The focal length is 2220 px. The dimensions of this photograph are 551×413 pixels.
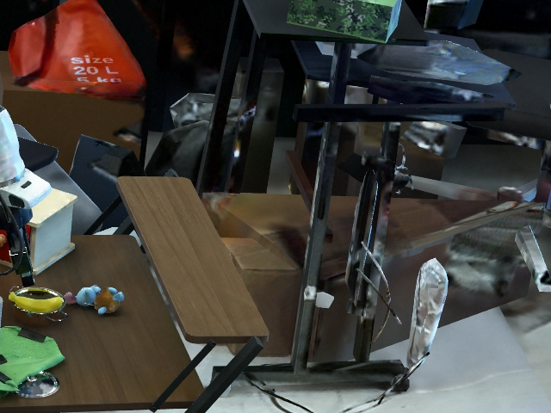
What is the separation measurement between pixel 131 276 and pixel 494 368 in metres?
1.556

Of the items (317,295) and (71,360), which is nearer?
(71,360)

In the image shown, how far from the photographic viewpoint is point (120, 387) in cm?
386.3

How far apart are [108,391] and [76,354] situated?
0.428ft

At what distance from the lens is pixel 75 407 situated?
3796 mm

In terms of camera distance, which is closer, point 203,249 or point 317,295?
point 203,249

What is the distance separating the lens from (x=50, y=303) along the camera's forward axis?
404.3cm

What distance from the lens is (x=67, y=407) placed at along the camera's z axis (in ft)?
12.440

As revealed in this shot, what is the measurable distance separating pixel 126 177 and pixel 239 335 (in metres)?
0.625

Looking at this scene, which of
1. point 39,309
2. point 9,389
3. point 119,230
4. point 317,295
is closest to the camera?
point 9,389

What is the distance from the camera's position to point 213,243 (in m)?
4.124

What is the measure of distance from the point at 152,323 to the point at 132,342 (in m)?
0.086

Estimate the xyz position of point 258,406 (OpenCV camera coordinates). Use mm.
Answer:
(-39, 470, 5223)

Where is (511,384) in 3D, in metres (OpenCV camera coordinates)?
(0.582, 0.438, 5.475)

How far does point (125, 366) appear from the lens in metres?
3.932

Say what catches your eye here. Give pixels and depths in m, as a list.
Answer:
- silver pot lid (45, 385): 3.830 m

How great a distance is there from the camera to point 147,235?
4.117 metres

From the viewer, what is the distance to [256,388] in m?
5.296
